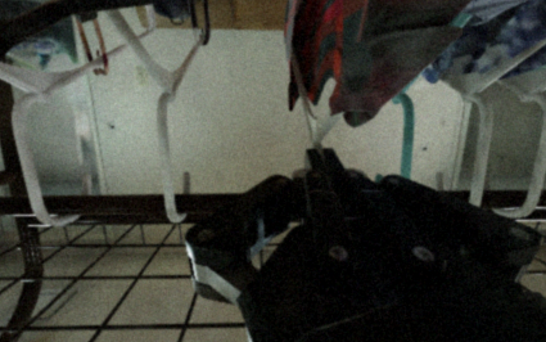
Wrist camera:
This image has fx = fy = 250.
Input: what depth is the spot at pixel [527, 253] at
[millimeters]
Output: I'd say 85 millimeters.
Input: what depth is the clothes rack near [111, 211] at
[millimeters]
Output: I'd say 201 millimeters.
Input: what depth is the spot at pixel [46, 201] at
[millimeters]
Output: I'd say 199 millimeters.
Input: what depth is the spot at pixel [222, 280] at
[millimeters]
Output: I'd say 83 millimeters.
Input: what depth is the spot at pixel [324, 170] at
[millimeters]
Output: I'd say 137 millimeters.
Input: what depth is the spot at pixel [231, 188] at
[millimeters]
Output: I'd say 2006 millimeters.
